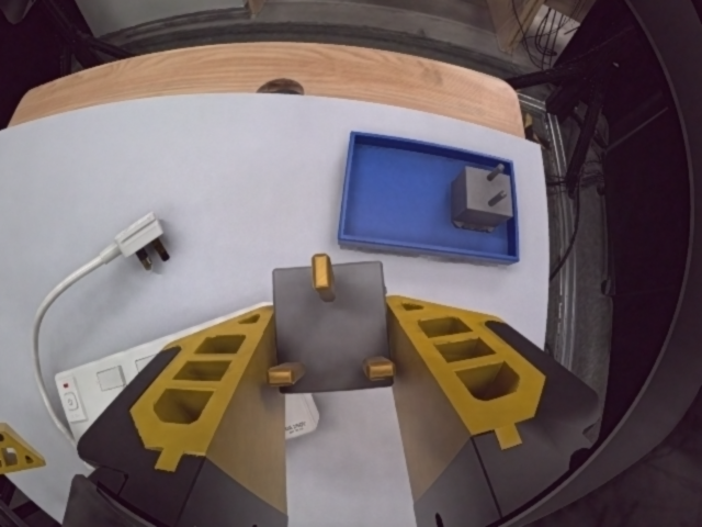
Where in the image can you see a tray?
[391,179]

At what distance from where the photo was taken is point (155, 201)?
21.0cm

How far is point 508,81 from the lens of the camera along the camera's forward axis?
0.889 meters

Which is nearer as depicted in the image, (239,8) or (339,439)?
(339,439)

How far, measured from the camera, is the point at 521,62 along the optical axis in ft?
3.396

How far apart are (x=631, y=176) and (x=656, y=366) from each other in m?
1.240

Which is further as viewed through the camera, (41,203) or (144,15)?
(144,15)

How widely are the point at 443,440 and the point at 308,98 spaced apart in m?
0.257

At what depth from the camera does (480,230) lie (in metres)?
0.209

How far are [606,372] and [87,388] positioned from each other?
136.2 cm

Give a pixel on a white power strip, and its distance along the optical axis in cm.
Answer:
(101, 376), 15.9 cm

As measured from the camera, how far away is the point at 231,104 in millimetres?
227

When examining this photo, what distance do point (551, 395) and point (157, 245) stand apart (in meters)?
0.237

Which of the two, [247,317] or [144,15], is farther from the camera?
[144,15]

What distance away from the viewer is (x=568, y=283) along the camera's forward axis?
0.816 m

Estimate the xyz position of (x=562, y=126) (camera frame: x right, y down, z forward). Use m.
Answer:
(0.885, -0.572, 0.974)

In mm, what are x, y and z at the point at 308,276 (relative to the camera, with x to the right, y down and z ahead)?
(-12, 4, 85)

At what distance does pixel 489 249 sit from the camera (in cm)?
21.1

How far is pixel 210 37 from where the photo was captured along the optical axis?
0.981 metres
